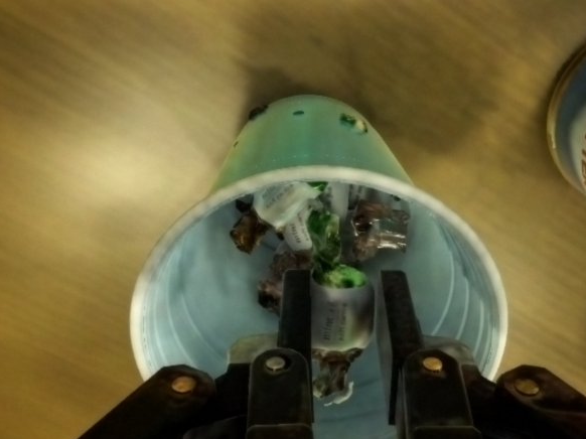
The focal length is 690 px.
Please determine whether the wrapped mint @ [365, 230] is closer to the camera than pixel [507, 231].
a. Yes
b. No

a

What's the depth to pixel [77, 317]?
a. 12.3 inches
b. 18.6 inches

a

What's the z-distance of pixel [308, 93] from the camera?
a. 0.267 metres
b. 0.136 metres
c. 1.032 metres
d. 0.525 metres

a

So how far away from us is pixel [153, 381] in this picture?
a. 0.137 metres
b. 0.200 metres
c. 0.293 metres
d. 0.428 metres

a

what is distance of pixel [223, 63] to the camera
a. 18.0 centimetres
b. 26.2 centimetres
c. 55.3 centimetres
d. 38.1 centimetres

b

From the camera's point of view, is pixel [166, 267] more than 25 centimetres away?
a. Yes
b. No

b

